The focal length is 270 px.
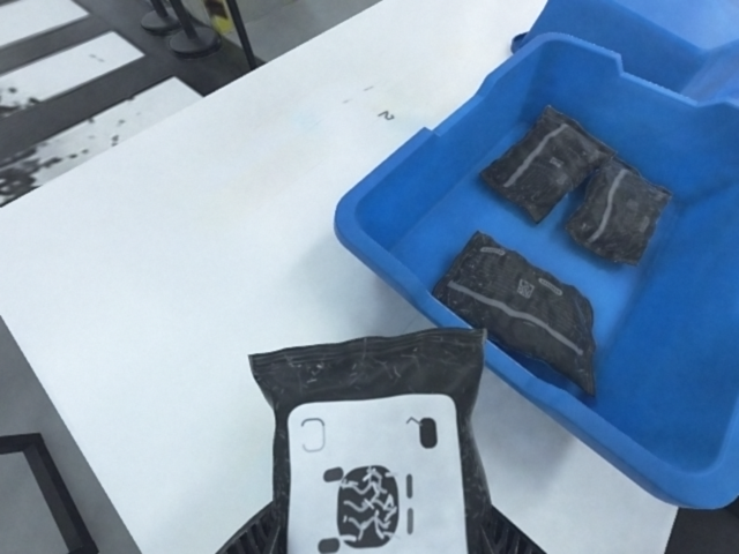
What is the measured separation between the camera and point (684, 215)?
26.3cm

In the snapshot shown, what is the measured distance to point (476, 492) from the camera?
90mm

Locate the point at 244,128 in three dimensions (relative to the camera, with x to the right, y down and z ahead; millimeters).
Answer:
(-148, -176, 321)

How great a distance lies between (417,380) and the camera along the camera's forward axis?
97mm

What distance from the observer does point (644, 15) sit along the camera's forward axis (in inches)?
11.24

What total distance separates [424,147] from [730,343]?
216mm

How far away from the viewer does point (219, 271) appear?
0.797ft

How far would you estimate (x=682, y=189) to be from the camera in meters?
0.271

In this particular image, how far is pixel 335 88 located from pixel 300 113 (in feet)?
0.213

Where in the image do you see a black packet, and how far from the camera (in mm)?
(337, 476), 90 mm

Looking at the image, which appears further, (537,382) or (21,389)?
(21,389)

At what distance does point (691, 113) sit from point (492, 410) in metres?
0.315

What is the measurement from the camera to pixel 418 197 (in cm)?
23.9

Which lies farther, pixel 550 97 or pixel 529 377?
pixel 550 97

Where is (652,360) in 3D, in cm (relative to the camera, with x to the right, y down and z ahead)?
(18.6, 5.5, 17.8)

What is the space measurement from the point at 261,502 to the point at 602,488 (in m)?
0.223

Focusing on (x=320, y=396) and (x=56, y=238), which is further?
(x=56, y=238)

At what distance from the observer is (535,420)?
7.72 inches
